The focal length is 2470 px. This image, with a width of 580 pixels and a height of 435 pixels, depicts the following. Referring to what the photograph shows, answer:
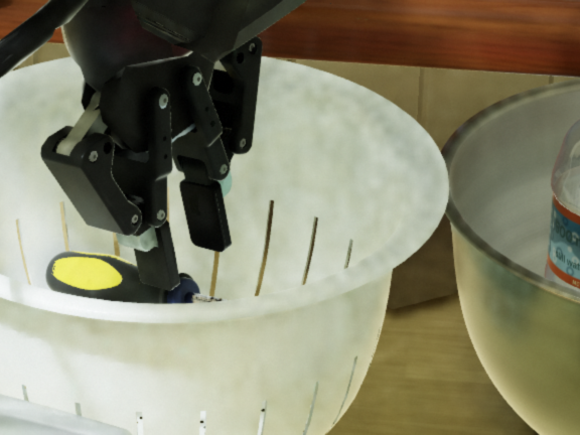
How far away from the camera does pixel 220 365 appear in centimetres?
110.2

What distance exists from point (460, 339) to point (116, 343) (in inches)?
11.87

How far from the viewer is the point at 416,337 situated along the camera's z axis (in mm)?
1343

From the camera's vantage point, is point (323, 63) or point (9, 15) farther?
point (323, 63)

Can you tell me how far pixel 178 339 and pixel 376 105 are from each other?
205mm

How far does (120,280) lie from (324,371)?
149 millimetres

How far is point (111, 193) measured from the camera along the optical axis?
1.148 meters

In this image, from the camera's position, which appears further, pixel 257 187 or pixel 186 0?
pixel 257 187

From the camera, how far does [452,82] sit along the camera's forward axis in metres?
1.566

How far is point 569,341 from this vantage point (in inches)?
45.09

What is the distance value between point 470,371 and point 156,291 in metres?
0.191

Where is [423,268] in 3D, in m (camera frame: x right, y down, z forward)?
(0.076, 0.029, 1.402)

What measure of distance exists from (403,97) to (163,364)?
51.4 centimetres

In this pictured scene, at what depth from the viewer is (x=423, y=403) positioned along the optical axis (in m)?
1.288

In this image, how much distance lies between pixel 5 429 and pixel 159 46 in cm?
52.0

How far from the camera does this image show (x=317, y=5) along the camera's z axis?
135.1 centimetres

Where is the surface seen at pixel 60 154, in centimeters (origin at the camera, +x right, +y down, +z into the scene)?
(-10.5, -2.9, 113.5)

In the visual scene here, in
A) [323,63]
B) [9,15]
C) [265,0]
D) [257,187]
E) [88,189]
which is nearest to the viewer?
[265,0]

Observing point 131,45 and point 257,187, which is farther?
point 257,187

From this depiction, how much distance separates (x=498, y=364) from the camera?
3.931 ft

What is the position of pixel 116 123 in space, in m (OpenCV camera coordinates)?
(-0.081, -0.044, 1.148)

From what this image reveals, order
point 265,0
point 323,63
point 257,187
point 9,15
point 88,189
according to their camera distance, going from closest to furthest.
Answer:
point 265,0
point 88,189
point 257,187
point 9,15
point 323,63

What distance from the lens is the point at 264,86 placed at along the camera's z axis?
1270 mm
